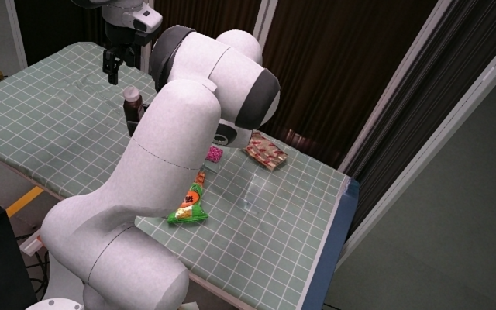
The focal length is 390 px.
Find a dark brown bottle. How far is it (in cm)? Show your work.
Pixel: (136, 108)
Edges: (124, 111), (143, 107)
Size in the image = sqrt((143 - 124)^2 + (111 - 107)^2) = 19 px
Physical size ≈ 5.6 cm
Distance = focal length * physical size / size in the image = 390 * 5.6 / 19 = 114.9 cm
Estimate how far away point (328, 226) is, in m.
1.199
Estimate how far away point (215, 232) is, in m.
1.088
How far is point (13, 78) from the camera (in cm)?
131.3
